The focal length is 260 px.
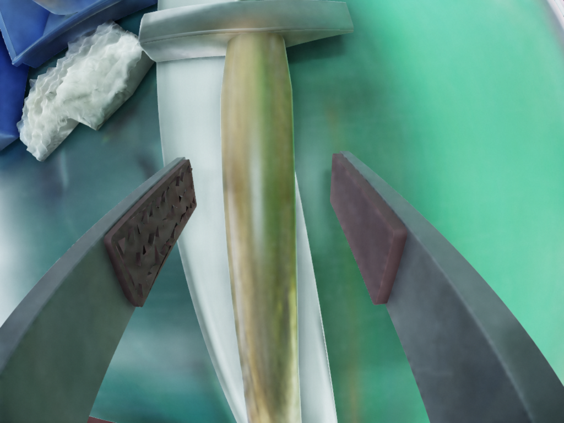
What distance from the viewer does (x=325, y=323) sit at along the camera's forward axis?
0.131 metres

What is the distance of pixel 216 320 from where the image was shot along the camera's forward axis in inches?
4.62

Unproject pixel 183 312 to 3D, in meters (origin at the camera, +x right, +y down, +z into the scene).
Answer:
(-0.055, 0.056, 0.129)

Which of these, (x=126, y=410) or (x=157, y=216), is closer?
(x=157, y=216)

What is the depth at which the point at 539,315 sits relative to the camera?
13.6 centimetres

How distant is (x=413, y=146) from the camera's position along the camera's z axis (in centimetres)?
12.9

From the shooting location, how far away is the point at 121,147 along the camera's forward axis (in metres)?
0.126

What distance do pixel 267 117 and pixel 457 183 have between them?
119 millimetres

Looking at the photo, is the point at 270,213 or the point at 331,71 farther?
the point at 331,71

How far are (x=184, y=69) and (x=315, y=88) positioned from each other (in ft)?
0.231

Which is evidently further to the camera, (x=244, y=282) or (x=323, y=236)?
(x=323, y=236)

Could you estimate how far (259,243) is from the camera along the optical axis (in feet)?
0.309

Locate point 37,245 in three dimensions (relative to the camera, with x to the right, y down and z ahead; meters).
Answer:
(-0.179, 0.025, 0.126)

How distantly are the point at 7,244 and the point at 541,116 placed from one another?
0.469m

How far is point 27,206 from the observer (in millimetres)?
125

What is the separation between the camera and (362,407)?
0.439ft

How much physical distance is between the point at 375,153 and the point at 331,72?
5.1cm
